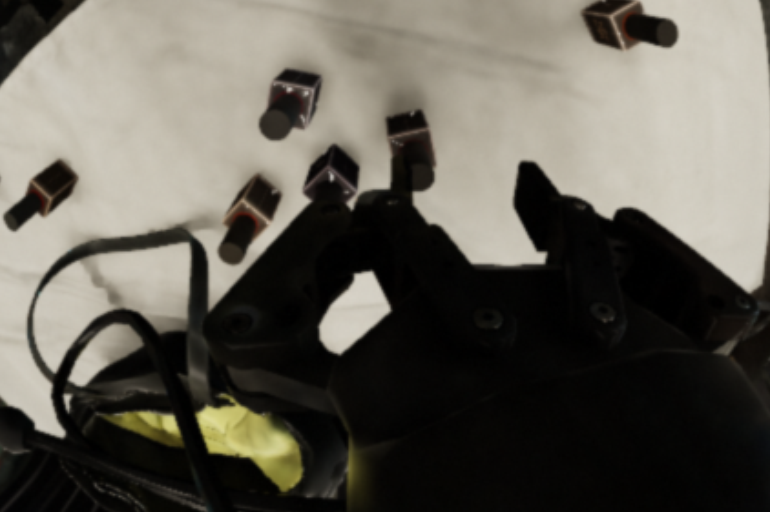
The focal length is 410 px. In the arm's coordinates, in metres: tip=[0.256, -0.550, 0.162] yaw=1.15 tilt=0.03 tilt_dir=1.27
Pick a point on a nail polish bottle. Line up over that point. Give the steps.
Nail polish bottle: pixel (48, 183)
Spot straight below the gripper: (427, 102)
Error right in the image ≈ -0.305 m
Error up in the image ≈ -0.048 m
Image right, in the arm's axes = (cos(yaw), sin(yaw)) = (cos(1.15), sin(1.15)) = (0.408, 0.913)
Image up, in the arm's axes = (-sin(yaw), cos(yaw)) = (-0.913, 0.408)
Move = error right * image right + error up * image up = -0.305 * (0.408, 0.913) + (-0.048) * (-0.913, 0.408) = (-0.081, -0.298) m
New position = tip + move = (0.256, -0.550) + (-0.081, -0.298) = (0.175, -0.848) m
Length of the move = sqrt((-0.081)^2 + (-0.298)^2) = 0.309 m
Already lined up (within 0.02 m)? 0.309 >= 0.02, so no
